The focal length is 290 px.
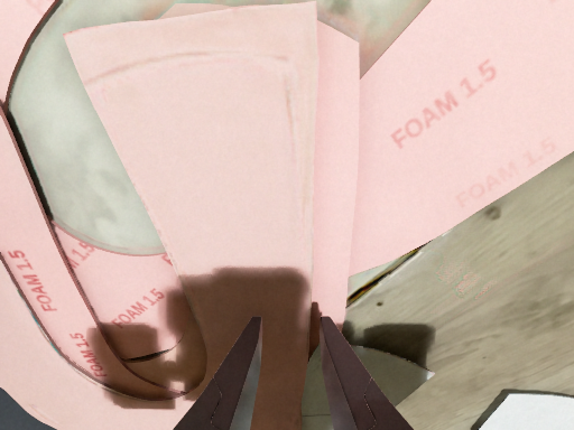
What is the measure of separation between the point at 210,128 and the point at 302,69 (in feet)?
0.124

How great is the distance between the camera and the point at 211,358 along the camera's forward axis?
16.9 centimetres

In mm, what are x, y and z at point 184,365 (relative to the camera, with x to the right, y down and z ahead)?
(-63, 93, 181)

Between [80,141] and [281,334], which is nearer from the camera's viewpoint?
[80,141]

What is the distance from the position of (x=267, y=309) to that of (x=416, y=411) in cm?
14.7

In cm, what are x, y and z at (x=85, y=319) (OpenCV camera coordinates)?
(-11.0, 5.7, 16.0)

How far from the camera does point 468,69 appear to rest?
102 mm

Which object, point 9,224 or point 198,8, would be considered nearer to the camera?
point 198,8

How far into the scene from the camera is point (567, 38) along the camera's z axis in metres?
0.097

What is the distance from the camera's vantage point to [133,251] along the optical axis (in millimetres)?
144

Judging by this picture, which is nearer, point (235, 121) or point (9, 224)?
point (235, 121)

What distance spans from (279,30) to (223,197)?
62 mm

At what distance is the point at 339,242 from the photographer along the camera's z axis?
0.438 feet

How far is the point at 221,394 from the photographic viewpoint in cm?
8.9

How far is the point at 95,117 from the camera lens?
0.114 m

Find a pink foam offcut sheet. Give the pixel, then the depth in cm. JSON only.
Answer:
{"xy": [42, 262], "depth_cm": 14.1}

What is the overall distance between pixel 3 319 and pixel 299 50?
0.201 meters

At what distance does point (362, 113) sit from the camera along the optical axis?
0.359 feet
